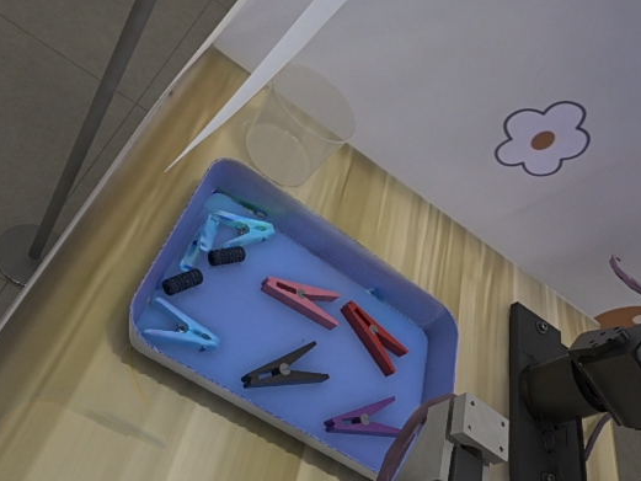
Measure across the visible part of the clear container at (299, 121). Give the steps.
True size ≈ 10.3 cm
Edges: (256, 165), (335, 86)
Size in the image = sqrt((335 - 256)^2 + (165 - 86)^2) = 112 px
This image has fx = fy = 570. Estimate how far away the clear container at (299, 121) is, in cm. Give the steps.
Depth = focal length * true size / size in the image = 570 * 10.3 / 112 = 52.4 cm
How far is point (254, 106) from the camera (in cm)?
56.4
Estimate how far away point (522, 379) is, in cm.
57.9
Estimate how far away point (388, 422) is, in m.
0.476
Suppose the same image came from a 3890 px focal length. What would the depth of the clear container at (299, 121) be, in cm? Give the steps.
Depth = focal length * true size / size in the image = 3890 * 10.3 / 112 = 357.7 cm
